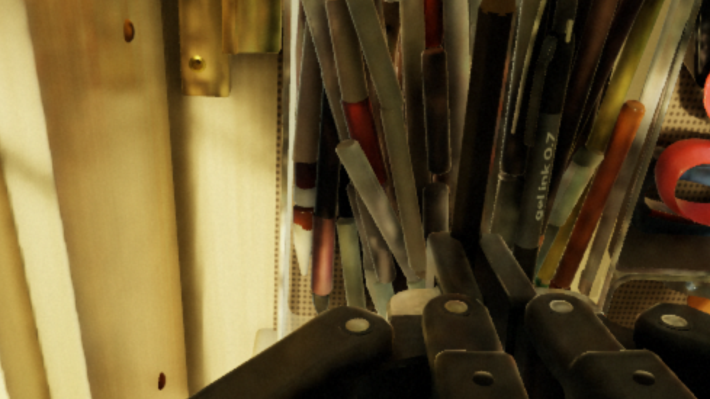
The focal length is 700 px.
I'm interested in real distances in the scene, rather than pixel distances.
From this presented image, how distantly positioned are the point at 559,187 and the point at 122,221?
6.78 inches

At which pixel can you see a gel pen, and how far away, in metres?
(551, 90), 0.265 metres

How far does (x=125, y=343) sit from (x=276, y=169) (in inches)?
4.23

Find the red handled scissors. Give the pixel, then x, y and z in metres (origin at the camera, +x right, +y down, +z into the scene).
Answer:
(687, 158), at (0.134, -0.016, 0.283)

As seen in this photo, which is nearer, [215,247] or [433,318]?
[433,318]

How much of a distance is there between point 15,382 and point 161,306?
0.126 m

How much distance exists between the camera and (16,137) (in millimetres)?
169

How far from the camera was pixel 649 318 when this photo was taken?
12.3 centimetres

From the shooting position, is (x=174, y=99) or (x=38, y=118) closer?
(x=38, y=118)

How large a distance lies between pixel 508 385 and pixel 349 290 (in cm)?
24.6

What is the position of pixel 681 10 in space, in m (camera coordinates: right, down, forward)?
(0.116, -0.067, 0.248)

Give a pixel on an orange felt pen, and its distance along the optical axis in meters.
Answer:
(627,121), 0.267 meters

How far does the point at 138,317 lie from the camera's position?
0.271 meters

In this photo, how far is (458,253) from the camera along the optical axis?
155 mm

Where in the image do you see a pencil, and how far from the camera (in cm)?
(474,141), 14.6 cm

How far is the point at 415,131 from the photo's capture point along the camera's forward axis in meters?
0.280

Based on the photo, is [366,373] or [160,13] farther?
[160,13]

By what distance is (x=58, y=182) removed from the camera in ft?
0.587

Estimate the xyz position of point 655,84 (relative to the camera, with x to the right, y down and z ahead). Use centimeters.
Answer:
(11.3, -4.3, 26.5)

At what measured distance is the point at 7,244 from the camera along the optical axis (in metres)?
0.180

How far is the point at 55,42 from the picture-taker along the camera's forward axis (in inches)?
6.83
